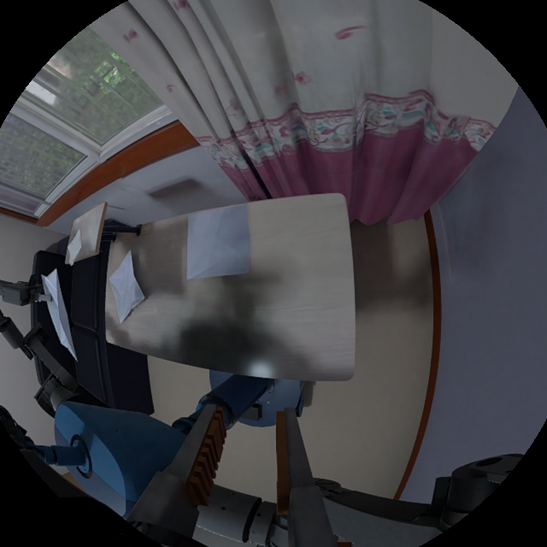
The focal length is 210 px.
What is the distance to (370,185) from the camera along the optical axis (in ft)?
2.505

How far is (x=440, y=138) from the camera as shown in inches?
15.99

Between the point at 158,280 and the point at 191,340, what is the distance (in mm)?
240

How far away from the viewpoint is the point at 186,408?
138.4 centimetres

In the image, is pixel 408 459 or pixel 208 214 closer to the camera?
pixel 208 214

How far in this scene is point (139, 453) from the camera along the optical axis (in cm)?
20.9

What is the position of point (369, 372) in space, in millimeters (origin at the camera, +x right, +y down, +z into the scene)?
(575, 590, 1094)

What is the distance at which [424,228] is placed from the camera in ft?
3.607

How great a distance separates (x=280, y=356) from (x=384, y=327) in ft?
2.842

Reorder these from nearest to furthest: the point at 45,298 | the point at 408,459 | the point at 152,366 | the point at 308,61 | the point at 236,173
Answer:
the point at 308,61 < the point at 45,298 < the point at 236,173 < the point at 408,459 < the point at 152,366

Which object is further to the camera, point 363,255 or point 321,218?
point 363,255

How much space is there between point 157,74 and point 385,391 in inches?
66.46

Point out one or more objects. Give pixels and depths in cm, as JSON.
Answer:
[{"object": "large white folded paper", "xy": [55, 308], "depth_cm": 36.0}, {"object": "creased paper square", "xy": [123, 279], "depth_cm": 70.6}, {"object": "white creased paper sheet", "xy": [209, 234], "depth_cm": 62.1}]

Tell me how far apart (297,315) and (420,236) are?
108.9 centimetres

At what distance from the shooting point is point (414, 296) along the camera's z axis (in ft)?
3.539

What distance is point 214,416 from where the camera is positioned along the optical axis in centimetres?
6.2

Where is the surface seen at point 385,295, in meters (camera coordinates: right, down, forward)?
(0.659, 0.128, 1.130)

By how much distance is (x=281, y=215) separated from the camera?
569 millimetres
